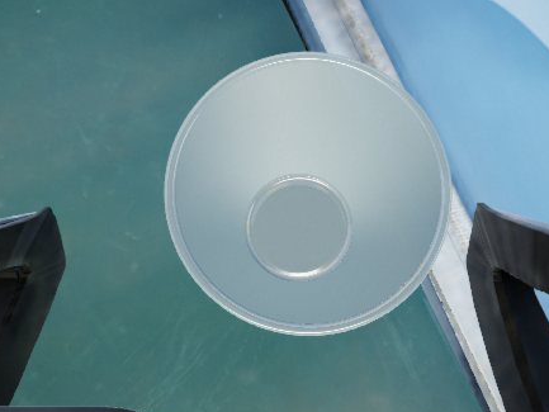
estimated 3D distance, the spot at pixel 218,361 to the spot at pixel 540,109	20.9 cm.
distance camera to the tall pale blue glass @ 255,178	24.3 cm.
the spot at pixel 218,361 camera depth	26.4 cm.
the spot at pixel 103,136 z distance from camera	28.3 cm.
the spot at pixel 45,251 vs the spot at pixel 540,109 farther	The spot at pixel 540,109.
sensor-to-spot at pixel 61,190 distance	27.9 cm.
